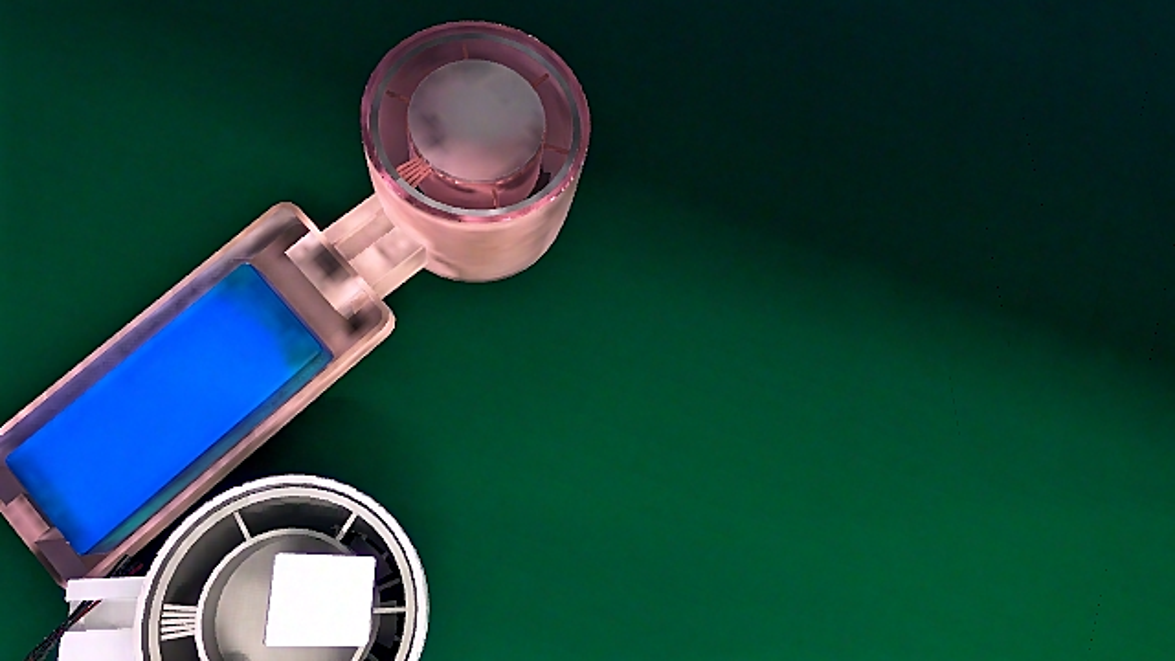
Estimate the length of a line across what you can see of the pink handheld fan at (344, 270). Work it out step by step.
Real span ≈ 19.5 cm
Endpoints: (42, 563), (562, 60)
Apparent span = √((562 − 42)² + (563 − 60)²) = 723 px
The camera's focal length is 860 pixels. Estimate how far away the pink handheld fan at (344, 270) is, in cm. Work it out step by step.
Depth = focal length × real span / apparent span = 860 × 19.5 / 723 = 23.2 cm
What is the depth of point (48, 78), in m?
0.28
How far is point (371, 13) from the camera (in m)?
0.30
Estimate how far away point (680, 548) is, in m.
0.26
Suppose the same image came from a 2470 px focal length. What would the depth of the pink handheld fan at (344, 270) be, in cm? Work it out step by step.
Depth = focal length × real span / apparent span = 2470 × 19.5 / 723 = 66.6 cm
